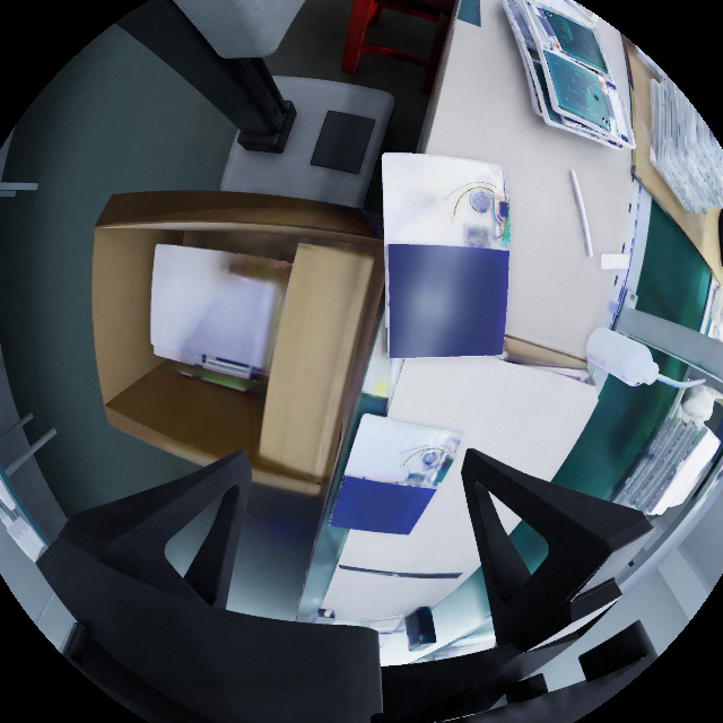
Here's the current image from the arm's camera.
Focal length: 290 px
Looking through the camera, the white-framed teal panel near (559, 101) is about 18 cm away.
From where the picture was taken, the grey metal post near (680, 339) is about 22 cm away.
Going straight from the white-framed teal panel near (559, 101) to the spot at (465, 216) covers 21 cm.
Checking the spot at (465, 216) against the spot at (129, 446), the one with less depth is the spot at (465, 216).
